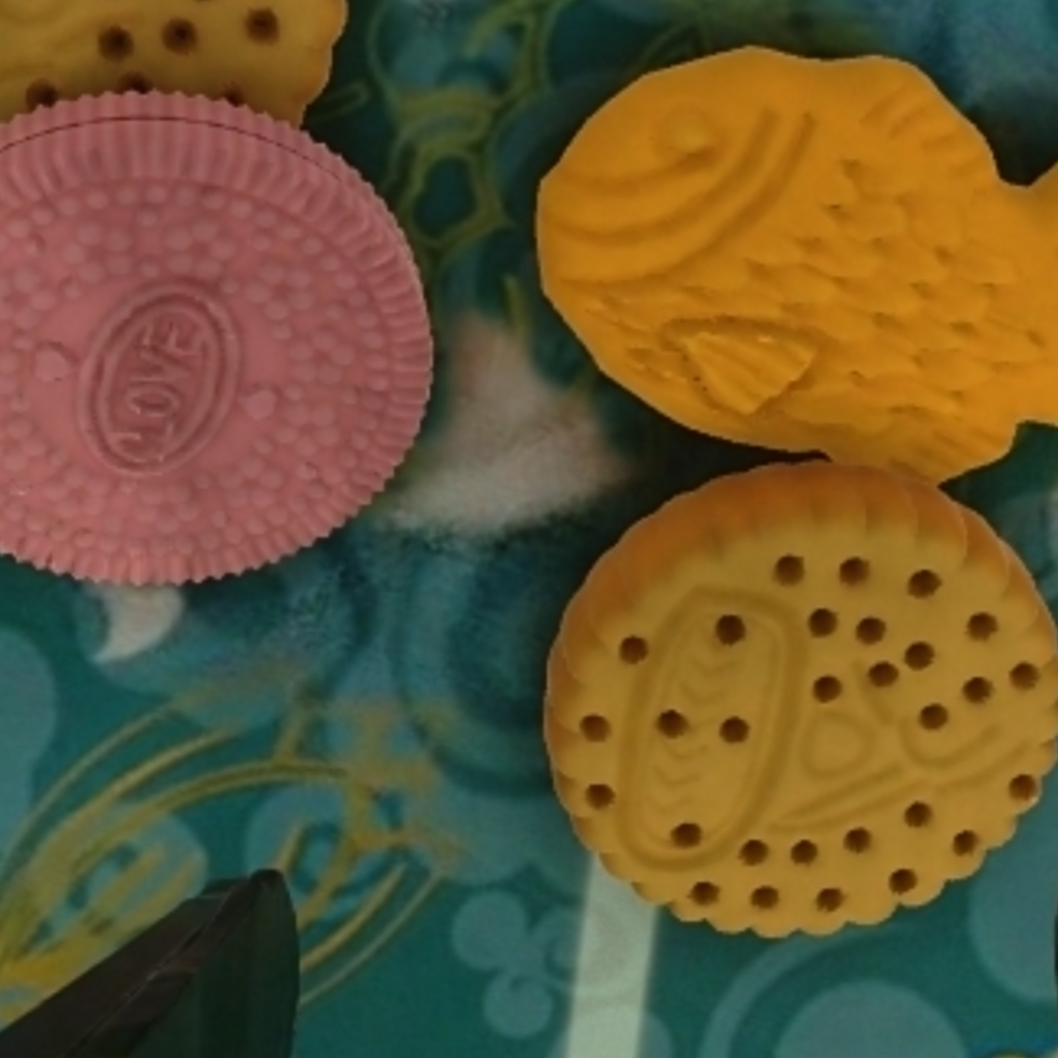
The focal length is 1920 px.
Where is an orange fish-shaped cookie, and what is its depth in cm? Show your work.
Location: (743, 193)
Opposite edges: (829, 455), (916, 68)
Span in the image = √((916 - 829)² + (455 - 68)²) = 397 px
Physical span ≈ 3.5 cm
Distance from the camera = focal length × physical span / span in the image = 1920 × 3.5 / 397 = 16.9 cm
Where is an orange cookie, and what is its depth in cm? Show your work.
Location: (877, 642)
Opposite edges: (550, 752), (1057, 643)
Span in the image = √((1057 - 550)² + (752 - 643)²) = 519 px
Physical span ≈ 4.7 cm
Distance from the camera = focal length × physical span / span in the image = 1920 × 4.7 / 519 = 17.4 cm
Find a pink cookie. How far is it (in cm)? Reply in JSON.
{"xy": [252, 278], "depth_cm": 15.0}
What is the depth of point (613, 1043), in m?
0.199
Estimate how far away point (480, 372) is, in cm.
17.4
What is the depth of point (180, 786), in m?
0.182
